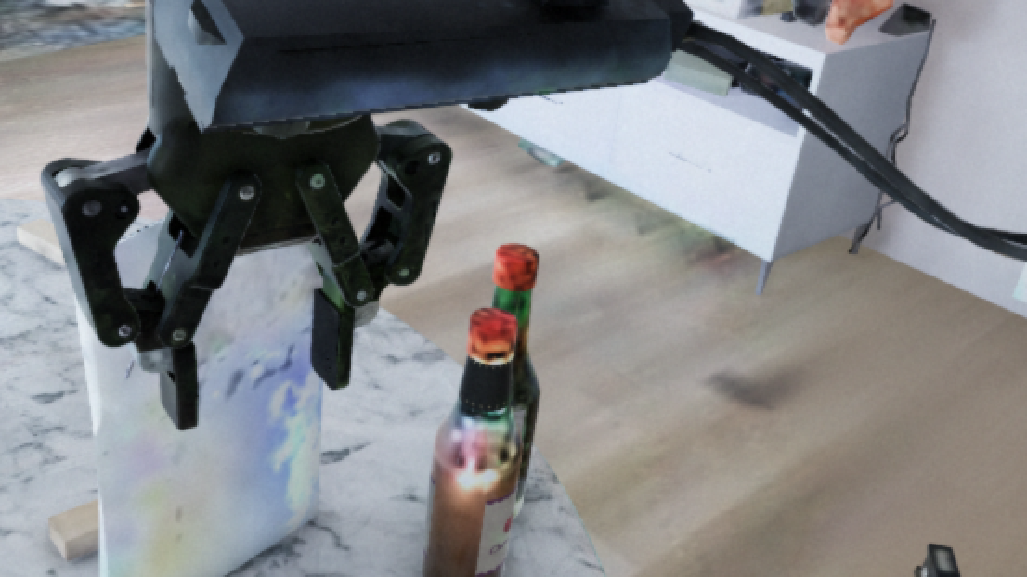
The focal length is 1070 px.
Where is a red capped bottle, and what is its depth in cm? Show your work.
Position in the image: (487, 449)
Opposite edges: (429, 474), (517, 485)
Span in pixels = √((517 - 429)² + (485 - 474)²) = 89 px
Actual span ≈ 4.9 cm
Distance from the camera = focal length × actual span / span in pixels = 1070 × 4.9 / 89 = 58.9 cm
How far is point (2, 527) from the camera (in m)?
0.62
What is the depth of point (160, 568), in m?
0.56
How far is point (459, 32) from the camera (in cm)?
26.6
